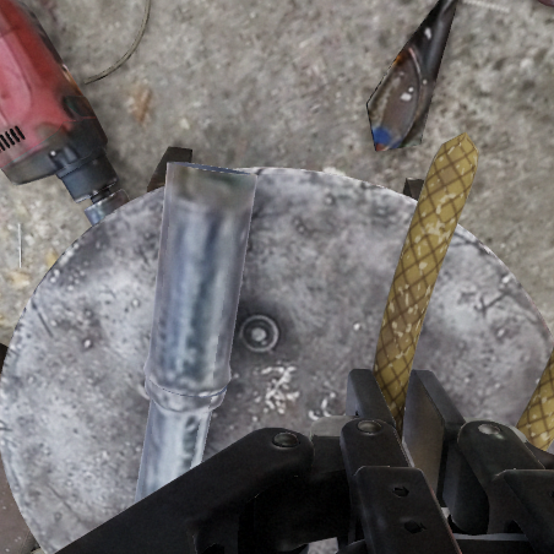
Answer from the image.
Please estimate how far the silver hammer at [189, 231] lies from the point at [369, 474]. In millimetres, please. 112 millimetres.
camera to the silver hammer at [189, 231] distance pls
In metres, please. 0.19 metres.
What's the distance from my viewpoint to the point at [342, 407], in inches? 9 inches.
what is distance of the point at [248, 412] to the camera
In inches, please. 9 inches.
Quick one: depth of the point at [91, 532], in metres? 0.08 metres.
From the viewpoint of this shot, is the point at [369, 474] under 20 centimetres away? Yes.
